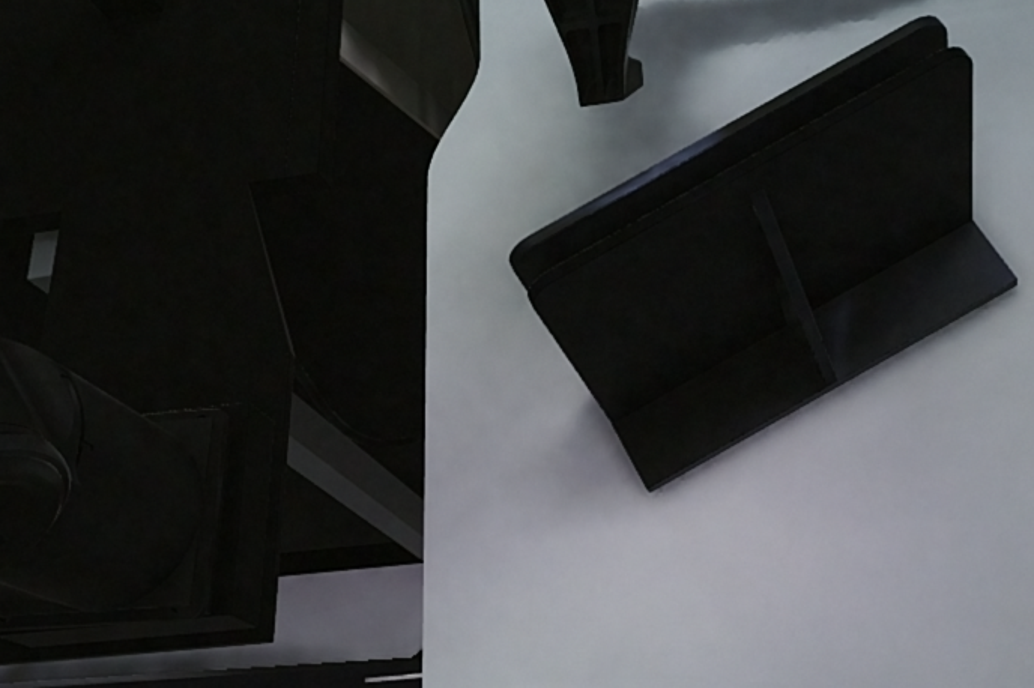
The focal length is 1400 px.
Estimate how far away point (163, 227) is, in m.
0.63
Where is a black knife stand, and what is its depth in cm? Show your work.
Position in the image: (816, 278)
Edge pixels: (577, 371), (972, 147)
Size in the image = √((972 - 577)² + (371 - 147)²) = 454 px
Real size ≈ 15.8 cm
Distance from the camera = focal length · real size / size in the image = 1400 · 15.8 / 454 = 48.7 cm
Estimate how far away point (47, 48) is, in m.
0.70
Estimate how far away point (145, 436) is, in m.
0.49
